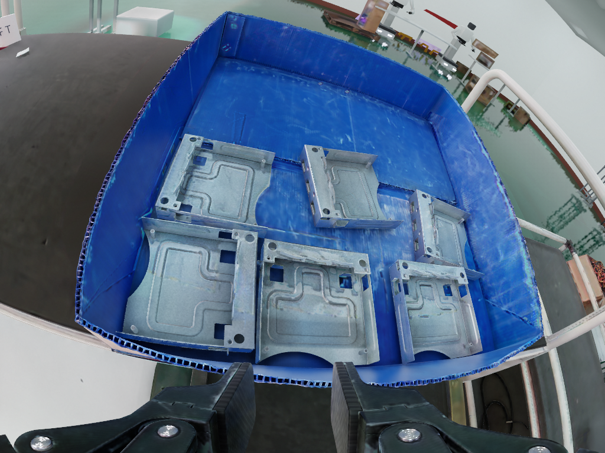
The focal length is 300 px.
| the black flexible cord @ (x=484, y=413) depth (from camera) | 85.6 cm. |
| the silver metal accessory @ (x=429, y=308) depth from viewpoint | 31.8 cm. |
| depth of pixel (x=545, y=403) | 54.6 cm. |
| estimated depth of pixel (x=9, y=161) | 25.4 cm. |
| pixel (x=481, y=210) camera depth | 40.6 cm. |
| pixel (x=311, y=97) camera distance | 46.2 cm. |
| pixel (x=129, y=157) depth from viewpoint | 21.5 cm. |
